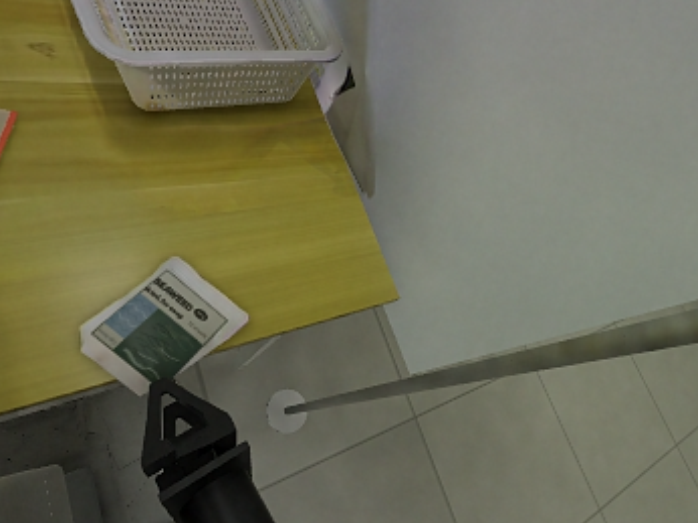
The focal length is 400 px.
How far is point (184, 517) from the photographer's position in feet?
0.875

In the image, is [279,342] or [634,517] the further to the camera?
[634,517]

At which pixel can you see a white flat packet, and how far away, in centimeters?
(180,328), 37.0 centimeters

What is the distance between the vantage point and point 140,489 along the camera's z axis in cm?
70.1

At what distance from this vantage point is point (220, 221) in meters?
0.445

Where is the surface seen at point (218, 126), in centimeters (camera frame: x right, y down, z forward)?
(-16.6, -16.2, 49.4)

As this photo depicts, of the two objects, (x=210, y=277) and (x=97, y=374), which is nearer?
(x=97, y=374)

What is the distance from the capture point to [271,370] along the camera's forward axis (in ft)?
3.691

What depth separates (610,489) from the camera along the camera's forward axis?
1483 mm

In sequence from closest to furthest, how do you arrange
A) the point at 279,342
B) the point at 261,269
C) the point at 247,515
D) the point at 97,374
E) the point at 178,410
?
1. the point at 247,515
2. the point at 97,374
3. the point at 178,410
4. the point at 261,269
5. the point at 279,342

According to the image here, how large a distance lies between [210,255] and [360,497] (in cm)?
97.3

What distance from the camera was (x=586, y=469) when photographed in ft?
4.830

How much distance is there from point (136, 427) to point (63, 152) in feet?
1.870

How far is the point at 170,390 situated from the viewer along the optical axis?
315 mm

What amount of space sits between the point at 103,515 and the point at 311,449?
1.781 ft

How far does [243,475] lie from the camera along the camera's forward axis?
0.291 meters

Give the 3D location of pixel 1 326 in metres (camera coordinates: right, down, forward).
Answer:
(-0.301, 0.058, 0.320)

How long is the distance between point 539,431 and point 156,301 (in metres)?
1.514
